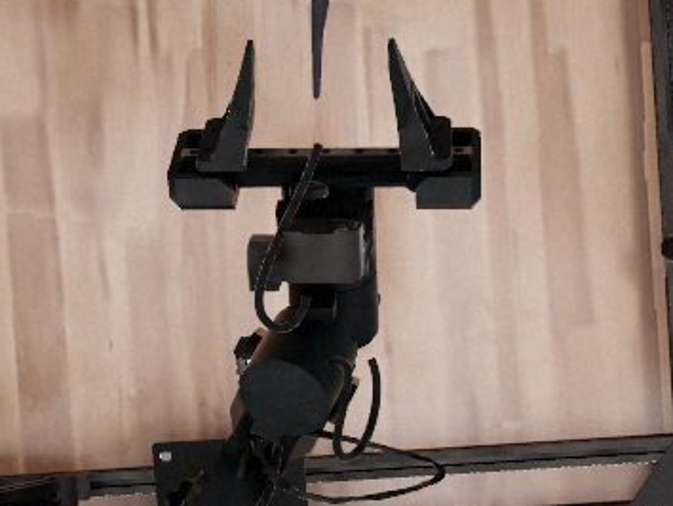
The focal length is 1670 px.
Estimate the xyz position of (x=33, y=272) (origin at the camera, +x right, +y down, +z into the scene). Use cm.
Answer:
(-25.4, 1.7, 140.0)

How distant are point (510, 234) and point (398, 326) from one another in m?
0.12

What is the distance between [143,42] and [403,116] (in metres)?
0.46

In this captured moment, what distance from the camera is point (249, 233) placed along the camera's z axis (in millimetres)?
1390

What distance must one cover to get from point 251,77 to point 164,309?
17.94 inches

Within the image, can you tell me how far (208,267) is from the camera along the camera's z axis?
1393mm

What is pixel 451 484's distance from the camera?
1.39 m

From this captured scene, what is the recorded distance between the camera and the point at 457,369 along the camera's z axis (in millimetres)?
1387

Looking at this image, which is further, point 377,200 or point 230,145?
point 377,200

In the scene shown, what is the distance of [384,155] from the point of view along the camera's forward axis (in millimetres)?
1003

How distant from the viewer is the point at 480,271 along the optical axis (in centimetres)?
138.2

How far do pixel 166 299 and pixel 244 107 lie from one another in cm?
44.0

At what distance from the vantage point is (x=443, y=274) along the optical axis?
1.38 m

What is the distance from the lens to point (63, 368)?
4.603 feet

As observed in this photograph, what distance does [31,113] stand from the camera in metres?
1.39

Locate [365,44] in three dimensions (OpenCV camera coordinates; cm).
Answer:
(2.4, -17.2, 137.8)

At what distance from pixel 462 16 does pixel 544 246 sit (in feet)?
0.66

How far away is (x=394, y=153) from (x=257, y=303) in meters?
0.14

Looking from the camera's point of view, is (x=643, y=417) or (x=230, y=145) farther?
(x=643, y=417)

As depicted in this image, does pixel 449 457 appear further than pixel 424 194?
Yes

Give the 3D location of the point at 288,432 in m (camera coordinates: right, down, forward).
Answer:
(-0.029, 0.108, 1.004)
